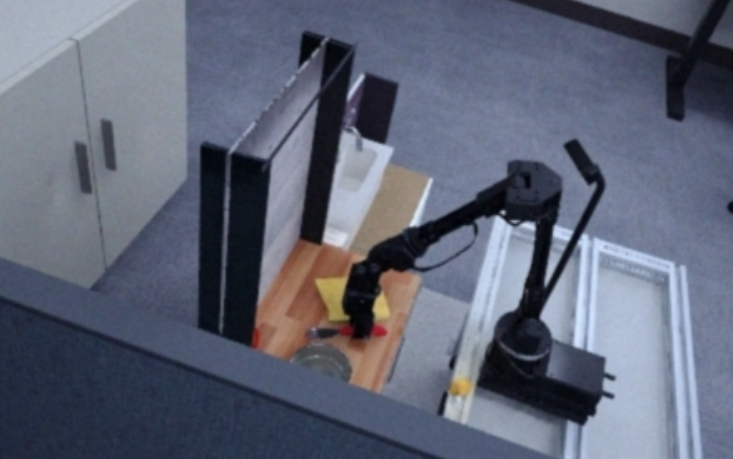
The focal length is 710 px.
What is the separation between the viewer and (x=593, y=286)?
1.419 meters

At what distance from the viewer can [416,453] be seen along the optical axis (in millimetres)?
807

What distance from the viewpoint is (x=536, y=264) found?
1.027 metres

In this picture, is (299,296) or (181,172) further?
(181,172)

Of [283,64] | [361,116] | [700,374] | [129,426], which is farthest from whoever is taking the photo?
[283,64]

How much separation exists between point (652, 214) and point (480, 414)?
1701 millimetres

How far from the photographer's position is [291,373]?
2.790 ft

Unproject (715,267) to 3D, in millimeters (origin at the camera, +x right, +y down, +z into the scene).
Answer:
(1226, 135, 2433)

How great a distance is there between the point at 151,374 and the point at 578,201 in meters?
2.024

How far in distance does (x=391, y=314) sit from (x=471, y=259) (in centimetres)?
102.9

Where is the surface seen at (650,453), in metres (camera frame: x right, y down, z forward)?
(0.490, 0.386, 1.189)

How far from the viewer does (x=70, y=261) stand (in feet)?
5.637

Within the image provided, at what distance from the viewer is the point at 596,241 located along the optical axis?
1.529 m

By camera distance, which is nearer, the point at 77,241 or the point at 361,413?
the point at 361,413

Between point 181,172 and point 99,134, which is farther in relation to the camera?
point 181,172

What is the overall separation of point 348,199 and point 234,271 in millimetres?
538

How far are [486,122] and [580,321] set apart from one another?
1.653 meters

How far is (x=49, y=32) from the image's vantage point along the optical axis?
4.800 ft

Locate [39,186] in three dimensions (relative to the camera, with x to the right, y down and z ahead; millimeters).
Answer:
(-678, -89, 1496)

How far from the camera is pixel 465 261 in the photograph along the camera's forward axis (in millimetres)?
2240

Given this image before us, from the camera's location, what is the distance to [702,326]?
7.225ft

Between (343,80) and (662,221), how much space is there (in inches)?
73.09

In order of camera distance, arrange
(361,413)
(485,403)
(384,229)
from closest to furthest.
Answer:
(361,413), (485,403), (384,229)
